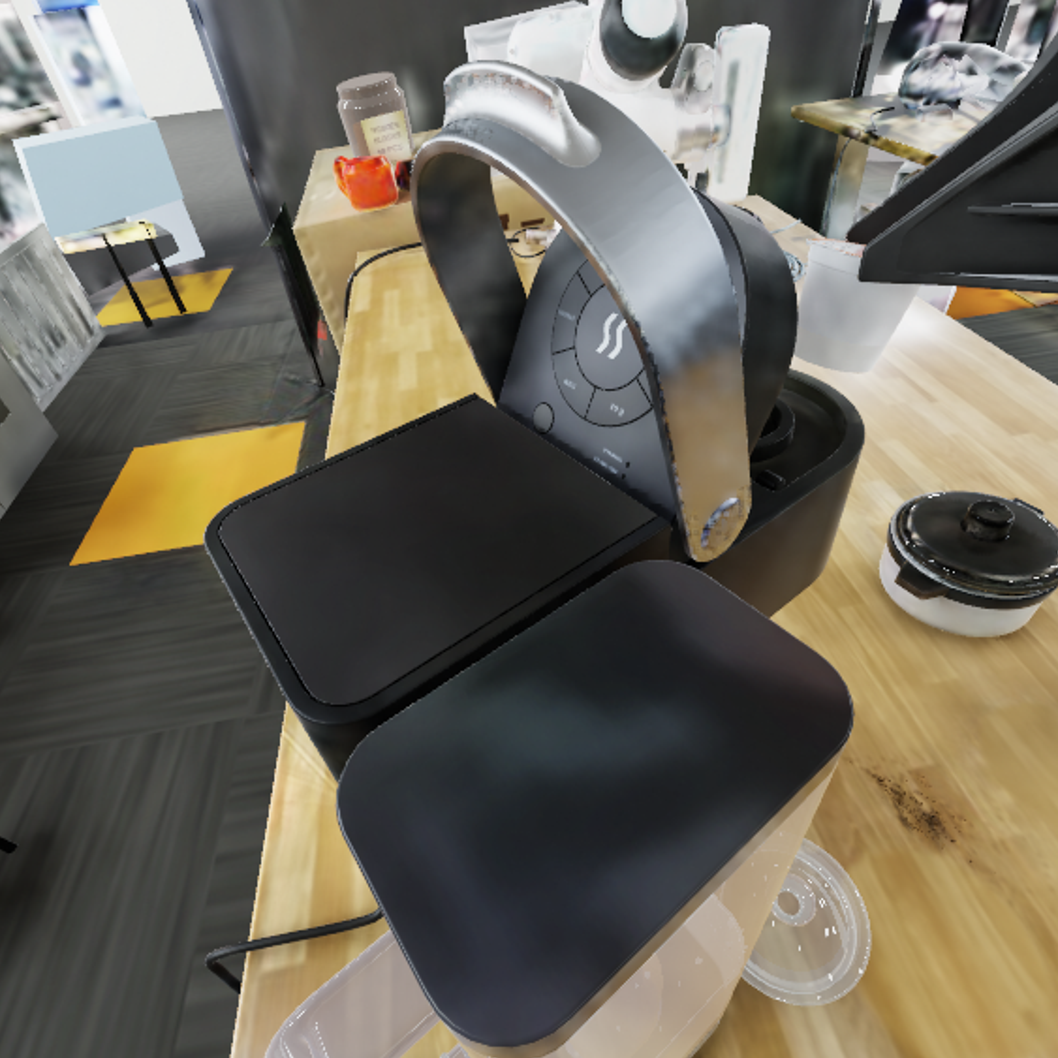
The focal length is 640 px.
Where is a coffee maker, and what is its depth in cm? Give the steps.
Position in the image: (324, 555)
Edges: (203, 535), (787, 260)
Span in the image = sqrt((787 - 203)^2 + (535 - 260)^2) = 646 px
Real span ≈ 22.3 cm
Distance from the camera = focal length * real span / span in the image = 640 * 22.3 / 646 = 22.1 cm
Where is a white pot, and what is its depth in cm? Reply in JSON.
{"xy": [1004, 615], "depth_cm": 49.9}
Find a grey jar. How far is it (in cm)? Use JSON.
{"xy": [369, 113], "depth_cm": 154.9}
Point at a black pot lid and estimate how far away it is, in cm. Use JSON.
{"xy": [989, 525], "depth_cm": 49.8}
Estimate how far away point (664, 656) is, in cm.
17.1
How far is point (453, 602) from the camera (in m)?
0.194
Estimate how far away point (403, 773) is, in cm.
15.3
